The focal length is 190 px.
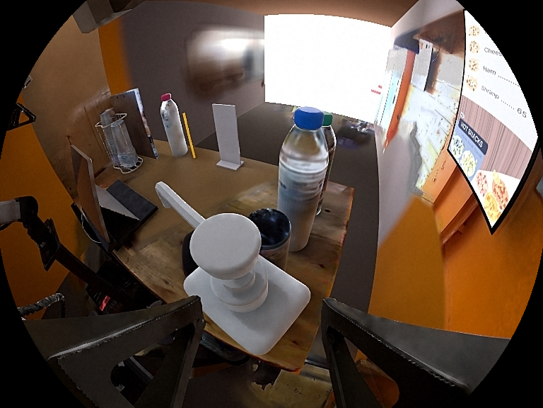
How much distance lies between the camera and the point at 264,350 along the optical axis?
0.09m

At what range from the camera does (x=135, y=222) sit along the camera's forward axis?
32.5 cm

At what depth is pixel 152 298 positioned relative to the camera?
1014 millimetres

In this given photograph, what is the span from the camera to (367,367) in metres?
0.72

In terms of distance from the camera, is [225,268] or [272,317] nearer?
[225,268]

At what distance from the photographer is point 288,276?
12.3 cm

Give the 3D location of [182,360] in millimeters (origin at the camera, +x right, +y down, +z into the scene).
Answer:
(-34, 59, 49)

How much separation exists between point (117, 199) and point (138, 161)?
0.629 feet

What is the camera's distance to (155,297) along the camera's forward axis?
104.0 cm

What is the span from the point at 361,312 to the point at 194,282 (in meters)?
0.11

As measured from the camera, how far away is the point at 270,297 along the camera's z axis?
4.36 inches

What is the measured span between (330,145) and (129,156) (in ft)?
1.86

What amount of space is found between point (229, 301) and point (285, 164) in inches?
5.56

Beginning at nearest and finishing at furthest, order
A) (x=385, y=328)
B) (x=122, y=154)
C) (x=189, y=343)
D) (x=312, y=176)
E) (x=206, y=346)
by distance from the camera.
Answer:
(x=385, y=328), (x=189, y=343), (x=312, y=176), (x=206, y=346), (x=122, y=154)

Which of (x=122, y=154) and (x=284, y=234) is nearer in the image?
(x=284, y=234)

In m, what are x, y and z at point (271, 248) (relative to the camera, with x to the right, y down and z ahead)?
(0.000, 0.038, 0.159)

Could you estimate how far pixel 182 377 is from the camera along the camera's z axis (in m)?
0.04

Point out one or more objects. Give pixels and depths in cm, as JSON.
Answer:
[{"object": "white sign stand", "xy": [230, 150], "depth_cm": 44.7}, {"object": "flat rectangular panel", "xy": [112, 219], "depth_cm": 32.6}, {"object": "bottle", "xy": [169, 121], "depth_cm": 42.8}]
